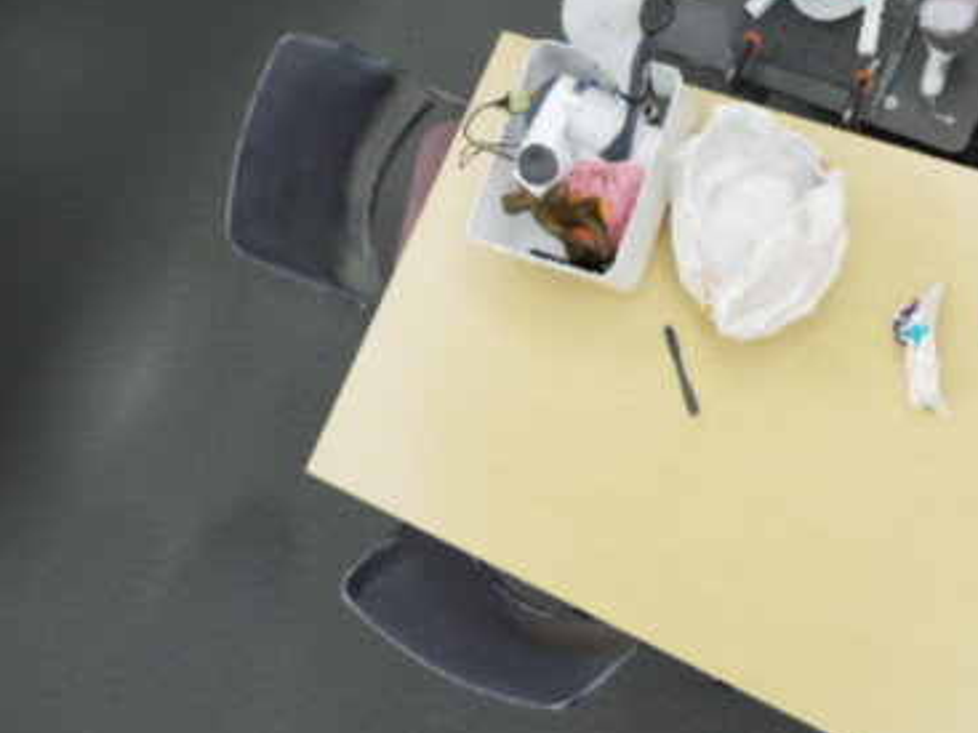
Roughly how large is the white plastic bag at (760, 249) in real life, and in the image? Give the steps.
Physical size ≈ 37.5 cm
Endpoints: (760, 109), (760, 338)
Size in the image = 338 - 109 = 229 px
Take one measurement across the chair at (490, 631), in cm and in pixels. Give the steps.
Physical size ≈ 46.9 cm
Endpoints: (354, 563), (596, 684)
Size in the image = sqrt((596 - 354)^2 + (684 - 563)^2) = 271 px
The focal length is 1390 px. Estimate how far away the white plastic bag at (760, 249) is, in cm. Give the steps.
Depth = focal length * physical size / size in the image = 1390 * 37.5 / 229 = 227.6 cm
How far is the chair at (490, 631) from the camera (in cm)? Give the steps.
Depth = focal length * physical size / size in the image = 1390 * 46.9 / 271 = 240.6 cm
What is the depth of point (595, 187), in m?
2.468
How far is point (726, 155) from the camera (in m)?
2.385
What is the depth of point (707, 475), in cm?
228.6
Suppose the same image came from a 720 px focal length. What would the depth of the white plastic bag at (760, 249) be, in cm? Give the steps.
Depth = focal length * physical size / size in the image = 720 * 37.5 / 229 = 117.9 cm
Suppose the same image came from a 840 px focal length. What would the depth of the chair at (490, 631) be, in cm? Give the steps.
Depth = focal length * physical size / size in the image = 840 * 46.9 / 271 = 145.4 cm
